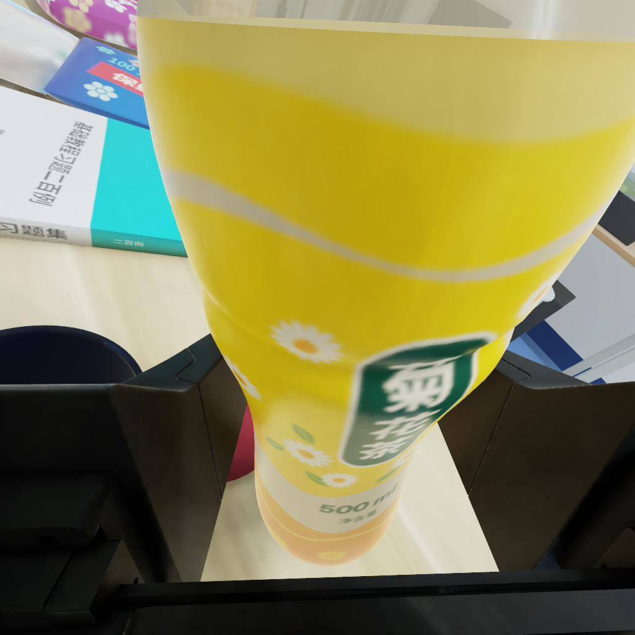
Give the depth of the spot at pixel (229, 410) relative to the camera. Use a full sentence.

The spot at pixel (229, 410) appears at a camera distance of 8.1 cm.

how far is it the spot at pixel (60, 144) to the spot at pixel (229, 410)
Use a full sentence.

The segment joining the spot at pixel (60, 144) and the spot at pixel (229, 410) has a length of 36.6 cm.

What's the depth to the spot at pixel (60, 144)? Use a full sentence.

Along the camera's viewing axis, the spot at pixel (60, 144) is 30.2 cm out.

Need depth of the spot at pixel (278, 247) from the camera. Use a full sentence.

The spot at pixel (278, 247) has a depth from the camera of 3.0 cm.

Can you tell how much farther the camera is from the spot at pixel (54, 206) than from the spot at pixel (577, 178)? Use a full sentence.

Behind the spot at pixel (577, 178), at a greater camera distance, sits the spot at pixel (54, 206), by 23.0 cm.

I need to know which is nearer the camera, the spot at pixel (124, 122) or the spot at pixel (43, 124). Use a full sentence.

Between the spot at pixel (124, 122) and the spot at pixel (43, 124), the one that comes first in depth is the spot at pixel (43, 124).

